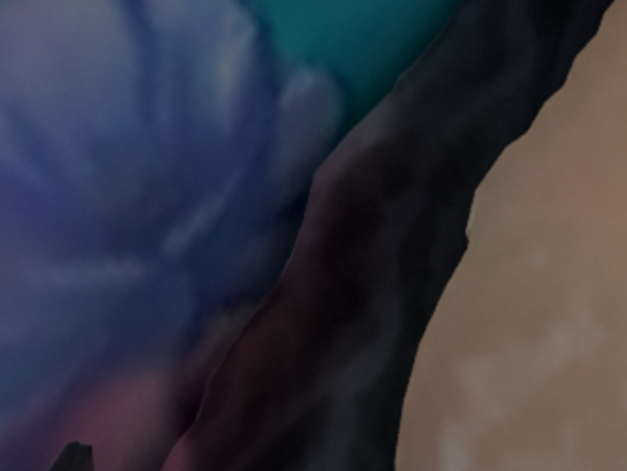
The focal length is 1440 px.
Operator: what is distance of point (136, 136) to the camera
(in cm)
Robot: 22.1
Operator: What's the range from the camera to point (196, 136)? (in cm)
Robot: 22.8
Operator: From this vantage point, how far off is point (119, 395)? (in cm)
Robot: 21.6
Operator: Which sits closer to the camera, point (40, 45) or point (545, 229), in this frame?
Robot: point (545, 229)
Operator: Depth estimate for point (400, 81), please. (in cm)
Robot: 24.7
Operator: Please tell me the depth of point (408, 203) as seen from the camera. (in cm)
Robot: 22.7
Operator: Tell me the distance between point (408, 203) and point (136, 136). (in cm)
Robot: 4.4
